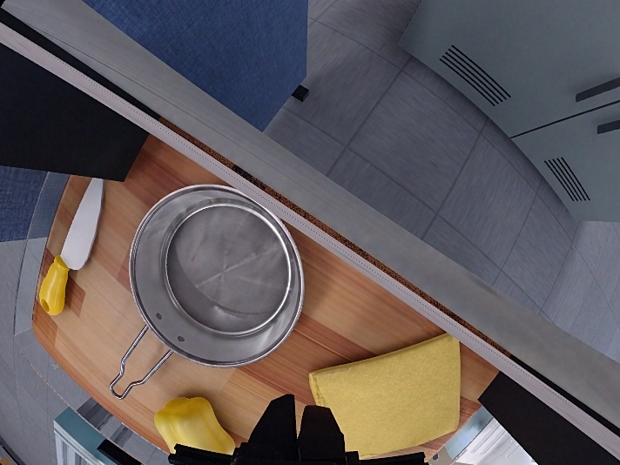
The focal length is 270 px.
Input: Checking: how far is the surface at (x=414, y=434) from my camera right now? Use centimeters.
Output: 16.1 cm
Input: how about the saucepan at (x=207, y=245), is it farther than 9 cm from the camera
Output: yes
Input: Check which of the surface at (x=416, y=417) and the surface at (x=385, y=1) is farther from the camera.
Output: the surface at (x=385, y=1)
Input: Can you tell how far the knife at (x=76, y=248) is from the camera? Use centimeters.
Output: 14.7 cm
Input: I need the actual distance from the knife at (x=76, y=248) to the saucepan at (x=207, y=245), not the on-screen one. Use centimeters.
Output: 11.2 cm
Input: How far apart, point to point, are the surface at (x=350, y=153) and the surface at (x=559, y=268)? Use centimeters.
Output: 90.4 cm
Input: The surface at (x=350, y=153) is how far from the camera? Use centimeters.
Output: 67.0 cm
